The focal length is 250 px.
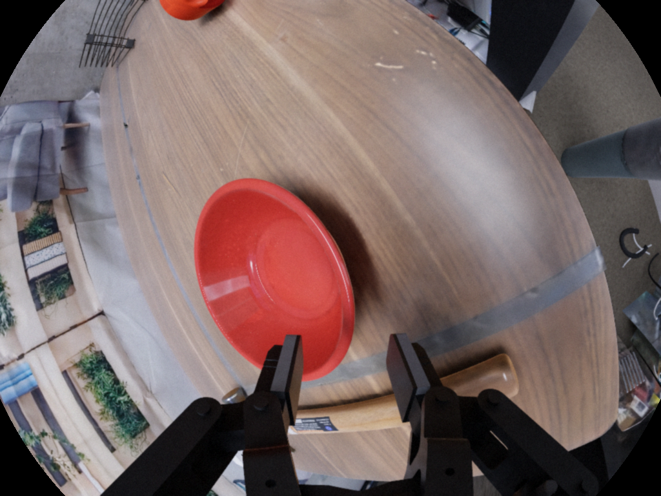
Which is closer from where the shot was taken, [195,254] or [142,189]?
[195,254]

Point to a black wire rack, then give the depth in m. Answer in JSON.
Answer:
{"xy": [130, 46], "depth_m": 0.342}

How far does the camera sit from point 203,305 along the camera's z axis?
0.334 metres

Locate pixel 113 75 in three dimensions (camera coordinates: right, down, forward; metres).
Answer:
(-0.713, -0.566, 0.458)

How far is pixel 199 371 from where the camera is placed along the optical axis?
432mm

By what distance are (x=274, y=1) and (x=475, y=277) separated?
0.316 metres

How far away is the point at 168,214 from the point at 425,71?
0.384 meters

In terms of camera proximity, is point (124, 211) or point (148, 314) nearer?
point (124, 211)

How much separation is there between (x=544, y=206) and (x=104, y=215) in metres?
0.884

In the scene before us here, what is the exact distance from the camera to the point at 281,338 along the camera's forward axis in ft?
0.732

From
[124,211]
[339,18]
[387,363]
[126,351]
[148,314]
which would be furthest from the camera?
[148,314]

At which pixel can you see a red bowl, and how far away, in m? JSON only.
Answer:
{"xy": [248, 224], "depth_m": 0.220}

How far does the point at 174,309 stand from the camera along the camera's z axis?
0.406 m

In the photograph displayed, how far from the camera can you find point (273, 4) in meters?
0.166

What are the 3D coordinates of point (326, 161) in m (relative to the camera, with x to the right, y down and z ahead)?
(-0.003, -0.067, 0.184)

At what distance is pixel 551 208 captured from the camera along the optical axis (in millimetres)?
113

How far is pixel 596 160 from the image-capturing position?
0.378 m

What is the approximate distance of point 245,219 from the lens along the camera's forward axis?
21.4 cm

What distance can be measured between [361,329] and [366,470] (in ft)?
0.853
